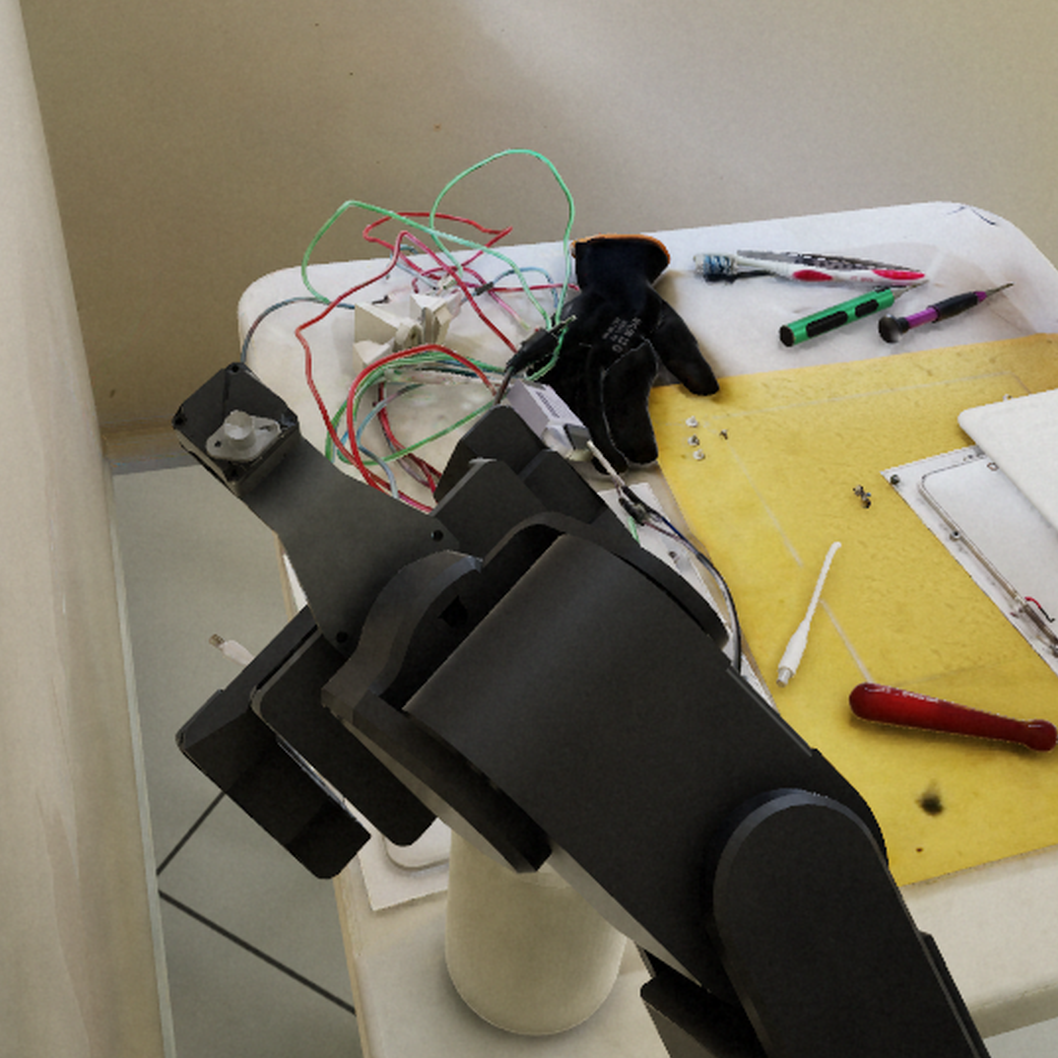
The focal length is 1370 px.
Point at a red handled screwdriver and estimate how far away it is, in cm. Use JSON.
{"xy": [966, 718], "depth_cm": 69.8}
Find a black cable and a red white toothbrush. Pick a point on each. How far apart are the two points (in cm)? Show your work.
Black cable: at (639, 503), depth ≈ 80.2 cm
Red white toothbrush: at (783, 268), depth ≈ 99.5 cm
Gap across the image ≈ 20.2 cm
Depth gap = 99.5 - 80.2 = 19.3 cm
Straight-line distance = sqrt(gap across the image^2 + depth gap^2) = sqrt(20.2^2 + 19.3^2) = 27.9 cm
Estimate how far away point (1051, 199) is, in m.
1.926
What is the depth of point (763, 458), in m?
0.856
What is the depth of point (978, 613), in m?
0.772
